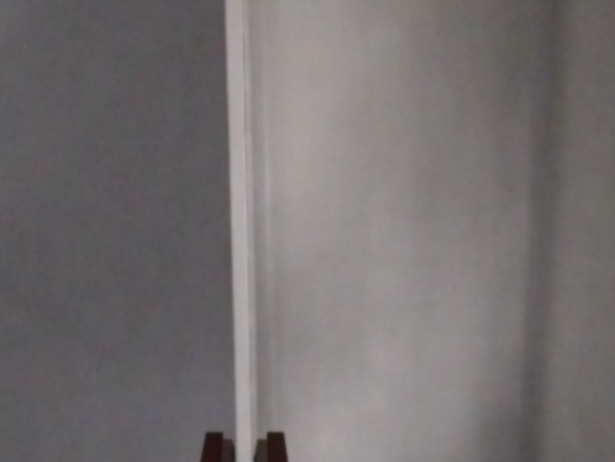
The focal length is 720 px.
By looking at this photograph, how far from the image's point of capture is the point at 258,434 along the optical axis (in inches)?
8.02

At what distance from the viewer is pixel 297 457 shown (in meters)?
0.209

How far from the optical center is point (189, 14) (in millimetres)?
362

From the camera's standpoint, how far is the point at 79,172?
1.183 ft

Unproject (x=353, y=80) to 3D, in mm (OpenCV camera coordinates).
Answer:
(12, -40, 204)

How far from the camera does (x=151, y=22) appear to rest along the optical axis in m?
0.360

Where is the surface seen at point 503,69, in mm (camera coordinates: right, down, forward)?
(53, -43, 209)

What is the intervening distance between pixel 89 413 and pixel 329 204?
0.755 feet

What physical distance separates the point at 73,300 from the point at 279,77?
8.41 inches

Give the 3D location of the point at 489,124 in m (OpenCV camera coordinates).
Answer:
(0.050, -0.029, 0.209)

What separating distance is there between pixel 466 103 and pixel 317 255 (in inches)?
2.29

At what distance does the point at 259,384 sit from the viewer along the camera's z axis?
204mm

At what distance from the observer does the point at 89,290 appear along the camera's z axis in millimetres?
365

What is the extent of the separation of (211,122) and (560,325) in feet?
0.713

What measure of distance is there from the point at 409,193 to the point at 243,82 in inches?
4.15

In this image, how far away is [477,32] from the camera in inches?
8.15

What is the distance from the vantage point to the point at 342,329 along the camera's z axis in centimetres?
20.8
